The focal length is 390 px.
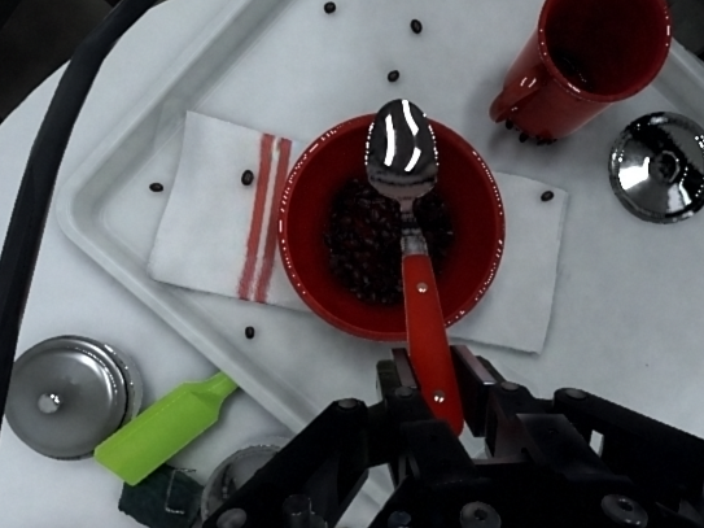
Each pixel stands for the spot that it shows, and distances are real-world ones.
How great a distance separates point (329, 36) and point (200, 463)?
387 millimetres

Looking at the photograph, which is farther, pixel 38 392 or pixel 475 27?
pixel 475 27

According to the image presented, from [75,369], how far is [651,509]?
0.362 metres

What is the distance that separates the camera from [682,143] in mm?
355

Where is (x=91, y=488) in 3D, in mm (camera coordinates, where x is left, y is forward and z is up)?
(226, 319, -200)

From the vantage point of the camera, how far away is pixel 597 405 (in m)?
0.108

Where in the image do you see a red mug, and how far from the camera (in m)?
(633, 42), 0.311 m

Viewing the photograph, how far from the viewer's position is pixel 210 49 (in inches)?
13.49

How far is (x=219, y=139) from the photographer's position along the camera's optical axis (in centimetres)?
34.5

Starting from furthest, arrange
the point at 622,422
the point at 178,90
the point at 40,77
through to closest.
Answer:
the point at 40,77 → the point at 178,90 → the point at 622,422

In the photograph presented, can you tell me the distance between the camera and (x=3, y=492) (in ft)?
1.044

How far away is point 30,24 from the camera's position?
115.2cm

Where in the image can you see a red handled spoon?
(410, 177)

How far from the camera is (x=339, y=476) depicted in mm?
109

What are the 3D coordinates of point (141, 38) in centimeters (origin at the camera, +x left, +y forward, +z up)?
(18.0, 37.1, 18.6)

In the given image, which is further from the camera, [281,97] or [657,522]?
[281,97]

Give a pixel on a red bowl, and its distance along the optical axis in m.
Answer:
(304, 196), 0.307 m

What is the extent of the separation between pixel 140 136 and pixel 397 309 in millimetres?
252

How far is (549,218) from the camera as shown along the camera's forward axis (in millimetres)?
344

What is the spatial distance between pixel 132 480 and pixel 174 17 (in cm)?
39.0
